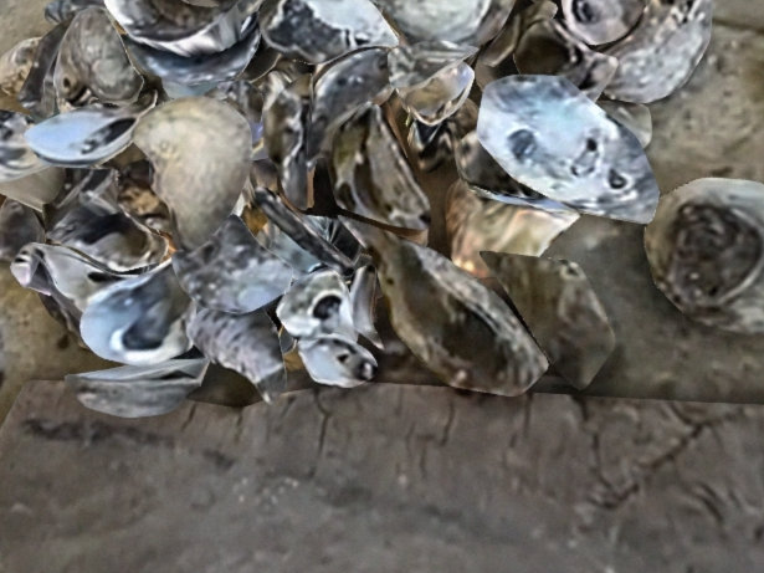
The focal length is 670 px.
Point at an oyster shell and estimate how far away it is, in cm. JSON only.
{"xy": [183, 142], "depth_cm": 21.9}
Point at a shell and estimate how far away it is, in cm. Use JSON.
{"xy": [553, 290], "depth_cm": 21.7}
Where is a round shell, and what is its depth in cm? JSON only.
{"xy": [741, 259], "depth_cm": 21.2}
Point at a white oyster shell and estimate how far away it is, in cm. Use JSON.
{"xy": [560, 127], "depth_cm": 22.6}
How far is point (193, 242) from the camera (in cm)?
20.3
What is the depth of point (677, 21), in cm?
23.4
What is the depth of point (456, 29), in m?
0.262
